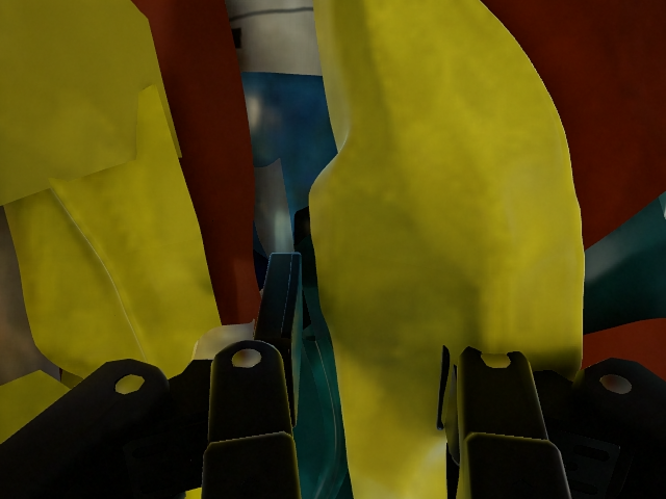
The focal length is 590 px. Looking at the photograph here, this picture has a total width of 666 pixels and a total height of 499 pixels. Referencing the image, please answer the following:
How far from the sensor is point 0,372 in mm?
150

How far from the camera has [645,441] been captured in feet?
0.284

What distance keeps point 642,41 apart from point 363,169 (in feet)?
0.184

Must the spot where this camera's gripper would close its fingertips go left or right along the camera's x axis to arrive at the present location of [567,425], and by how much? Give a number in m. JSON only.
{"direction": "right", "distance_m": 0.031}

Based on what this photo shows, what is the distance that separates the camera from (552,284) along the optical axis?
98 millimetres

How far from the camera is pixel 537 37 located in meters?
0.109

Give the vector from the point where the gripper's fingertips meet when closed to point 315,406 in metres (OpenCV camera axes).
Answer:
(-0.011, 0.036, 0.023)

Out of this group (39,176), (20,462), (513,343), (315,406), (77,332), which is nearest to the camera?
(20,462)

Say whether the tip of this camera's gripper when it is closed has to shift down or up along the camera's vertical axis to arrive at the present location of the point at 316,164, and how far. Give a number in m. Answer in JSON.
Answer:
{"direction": "up", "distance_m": 0.032}

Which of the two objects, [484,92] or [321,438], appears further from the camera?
[321,438]

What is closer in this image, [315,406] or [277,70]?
[277,70]

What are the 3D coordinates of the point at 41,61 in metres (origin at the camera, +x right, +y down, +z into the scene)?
(-0.055, -0.035, 0.111)

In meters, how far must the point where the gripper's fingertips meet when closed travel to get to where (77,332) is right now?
0.071

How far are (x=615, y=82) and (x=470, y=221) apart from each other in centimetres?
4.1

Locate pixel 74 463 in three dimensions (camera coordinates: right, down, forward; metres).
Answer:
(-0.036, 0.030, 0.082)

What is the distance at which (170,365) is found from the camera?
0.149 metres

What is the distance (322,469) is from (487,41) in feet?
0.419

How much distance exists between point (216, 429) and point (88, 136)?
0.069 metres

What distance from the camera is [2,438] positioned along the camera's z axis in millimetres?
148

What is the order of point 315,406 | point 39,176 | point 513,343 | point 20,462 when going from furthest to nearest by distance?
point 315,406, point 39,176, point 513,343, point 20,462

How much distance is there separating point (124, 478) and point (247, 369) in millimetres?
27

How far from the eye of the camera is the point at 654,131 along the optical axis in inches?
4.17

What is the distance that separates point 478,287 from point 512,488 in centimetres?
3.4

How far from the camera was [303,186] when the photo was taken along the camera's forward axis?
15.6 cm

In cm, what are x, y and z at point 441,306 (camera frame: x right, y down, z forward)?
(1.9, 1.0, 10.4)

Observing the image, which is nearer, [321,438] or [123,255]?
[123,255]

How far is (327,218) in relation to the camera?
4.38 inches
